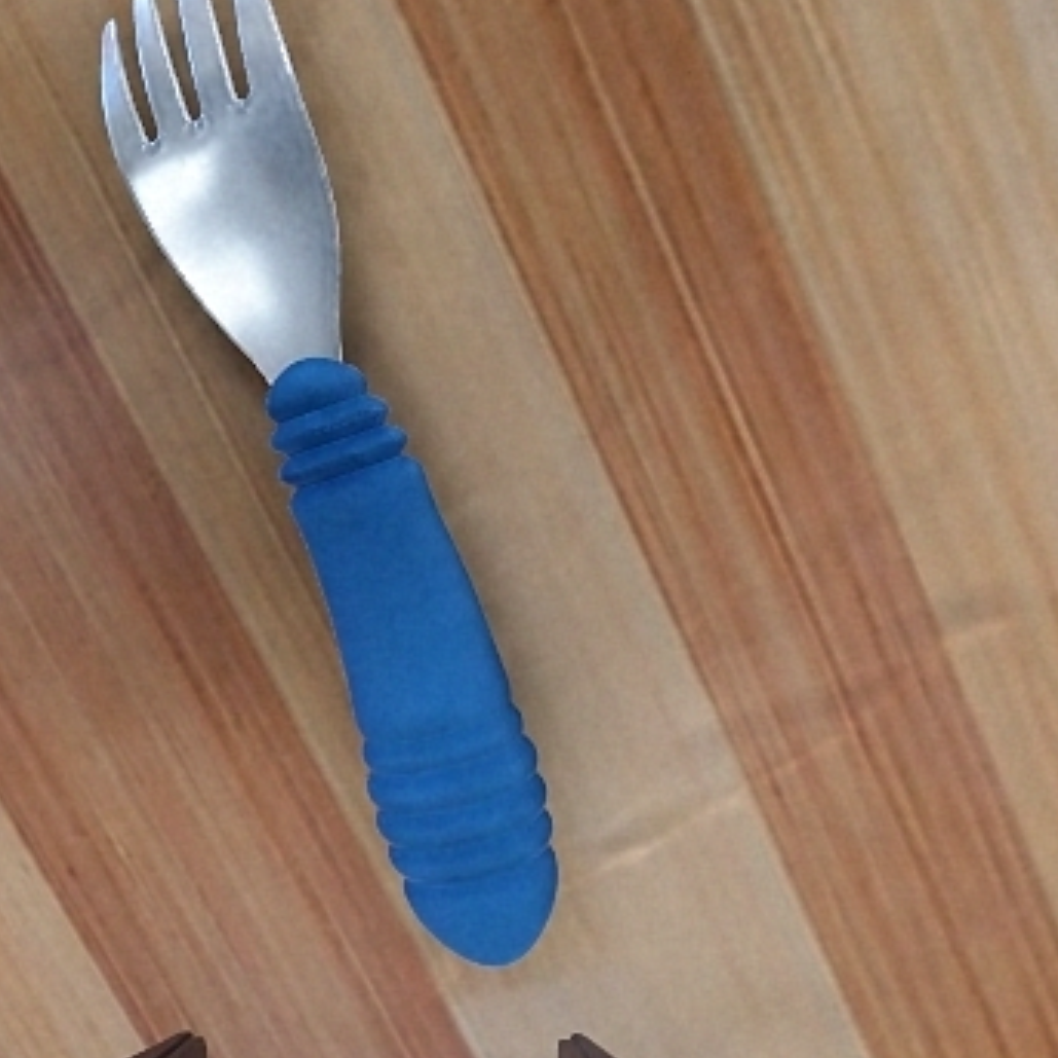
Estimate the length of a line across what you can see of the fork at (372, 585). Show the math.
Real span ≈ 11.8 cm
Edges: (191, 76), (507, 964)
Apparent span = √((507 − 191)² + (964 − 76)²) = 943 px
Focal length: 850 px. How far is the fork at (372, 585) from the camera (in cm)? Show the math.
Depth = focal length × real span ÷ apparent span = 850 × 11.8 ÷ 943 = 10.6 cm
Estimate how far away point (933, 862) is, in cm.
11.7
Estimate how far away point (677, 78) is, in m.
0.100
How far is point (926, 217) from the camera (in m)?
0.098
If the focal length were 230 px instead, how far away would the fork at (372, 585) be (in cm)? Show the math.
Depth = focal length × real span ÷ apparent span = 230 × 11.8 ÷ 943 = 2.9 cm
